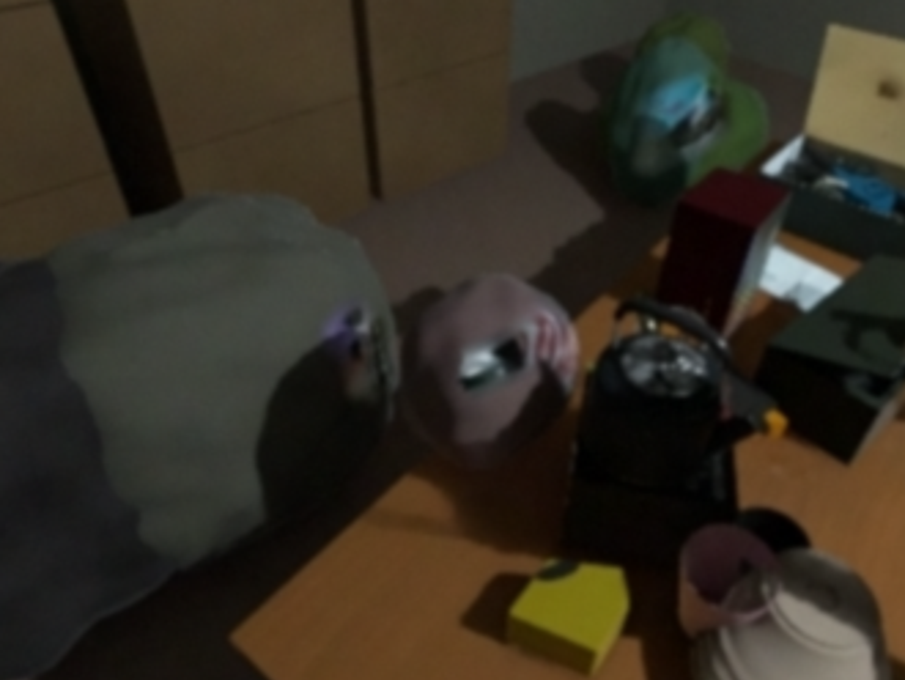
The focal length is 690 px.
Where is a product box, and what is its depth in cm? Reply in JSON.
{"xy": [739, 212], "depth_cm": 104.9}
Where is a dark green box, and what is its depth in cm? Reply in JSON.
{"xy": [876, 297], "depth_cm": 105.8}
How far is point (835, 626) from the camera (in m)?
0.675
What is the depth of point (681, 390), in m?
0.732
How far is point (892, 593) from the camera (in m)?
0.844
